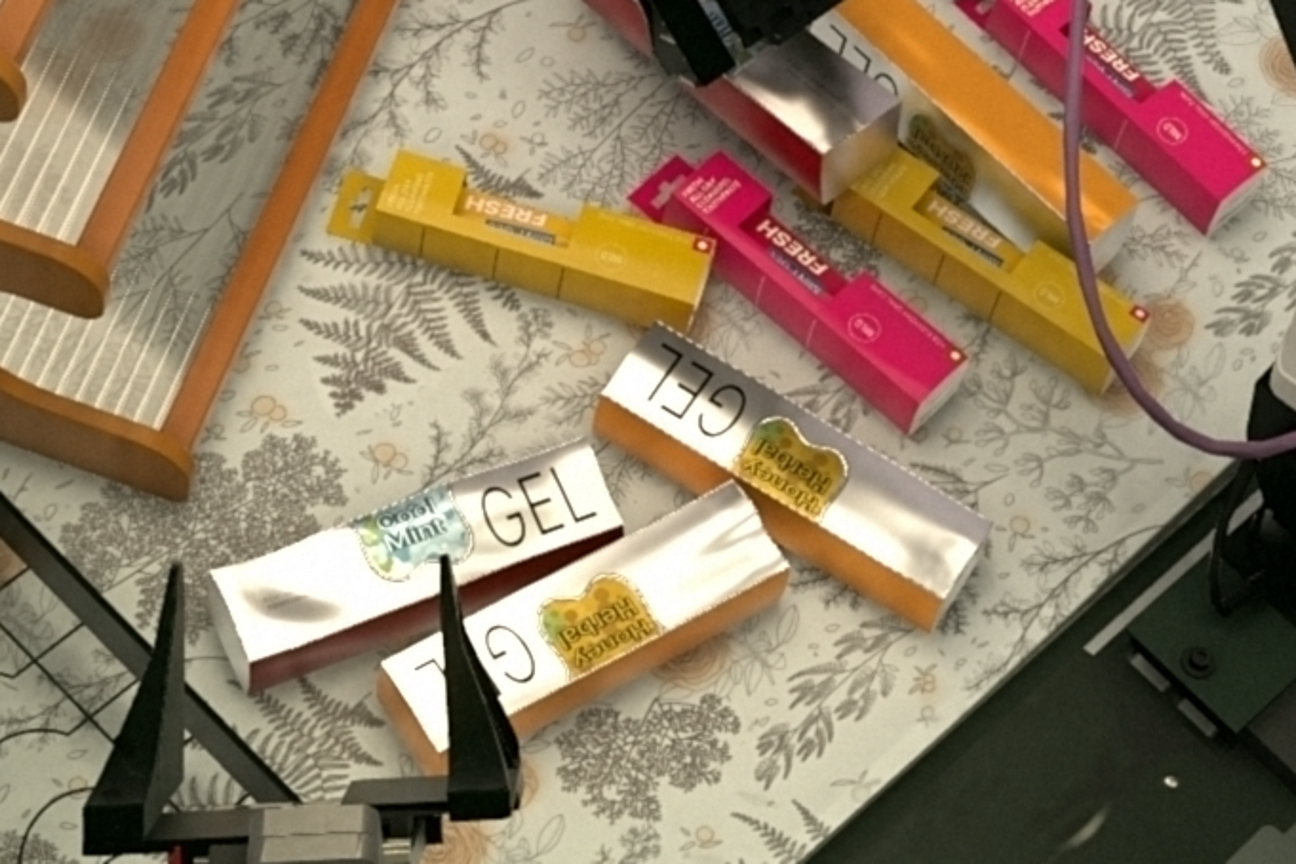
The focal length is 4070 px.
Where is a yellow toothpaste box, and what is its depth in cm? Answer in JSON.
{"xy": [467, 225], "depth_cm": 189.7}
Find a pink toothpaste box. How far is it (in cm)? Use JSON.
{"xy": [1177, 136], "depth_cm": 198.8}
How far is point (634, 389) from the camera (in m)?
1.864
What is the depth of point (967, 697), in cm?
185.3
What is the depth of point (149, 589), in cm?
181.4
